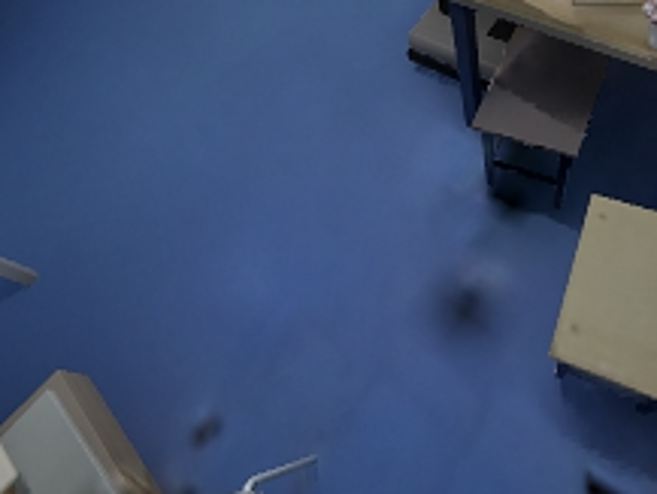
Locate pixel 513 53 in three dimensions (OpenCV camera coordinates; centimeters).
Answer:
(56.1, -58.6, 144.7)

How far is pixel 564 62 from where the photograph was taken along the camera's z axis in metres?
1.385

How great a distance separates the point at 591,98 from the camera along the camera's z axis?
52.17 inches

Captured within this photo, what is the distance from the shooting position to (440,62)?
1.881m

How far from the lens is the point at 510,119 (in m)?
1.381

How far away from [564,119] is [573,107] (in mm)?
47

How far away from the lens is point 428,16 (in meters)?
1.866

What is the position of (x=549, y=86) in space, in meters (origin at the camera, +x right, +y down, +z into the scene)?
(0.635, -0.459, 1.376)

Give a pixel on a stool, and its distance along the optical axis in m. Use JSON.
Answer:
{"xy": [531, 95], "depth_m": 1.384}

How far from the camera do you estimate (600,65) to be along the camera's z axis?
134.7 centimetres

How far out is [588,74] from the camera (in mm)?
1350

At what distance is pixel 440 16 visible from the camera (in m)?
1.848
